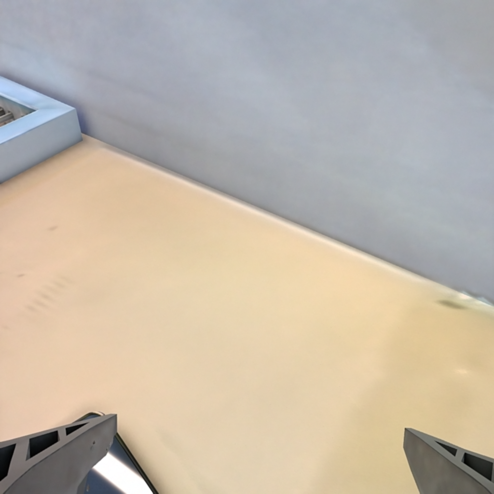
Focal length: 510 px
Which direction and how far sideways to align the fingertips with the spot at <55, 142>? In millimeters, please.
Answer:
Left 201mm
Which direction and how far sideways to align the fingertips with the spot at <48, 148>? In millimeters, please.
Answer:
Left 206mm
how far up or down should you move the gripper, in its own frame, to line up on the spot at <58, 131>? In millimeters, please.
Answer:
Up 97mm
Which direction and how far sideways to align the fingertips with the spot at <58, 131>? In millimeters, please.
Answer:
Left 198mm
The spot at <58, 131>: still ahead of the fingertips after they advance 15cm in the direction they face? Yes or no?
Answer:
Yes
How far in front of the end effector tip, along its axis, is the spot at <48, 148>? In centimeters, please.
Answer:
37.3cm
